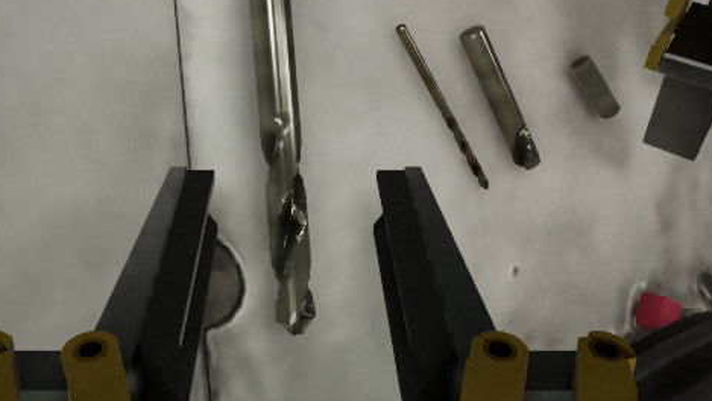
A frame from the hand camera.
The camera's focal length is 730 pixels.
Between the steel end mill at column 491, row 69 and the short steel rod at column 611, row 107, the one lying at greater depth is the short steel rod.
Along the optical axis, the small red cap at column 659, row 310 is offset behind the point at column 120, row 341 by 27.2 cm.
In this photo, of the point at column 270, row 73 and the point at column 143, row 337, the more distant one is the point at column 270, row 73.
The estimated depth of the point at column 462, row 146 from the camera is 31.8 cm.
By my estimate, the point at column 287, row 217 is 25.4 cm from the camera.
The distance between the lens and the point at column 563, row 359 is 13.7 cm.
In this image, the depth of the point at column 179, row 318 is roughly 14.2 cm.
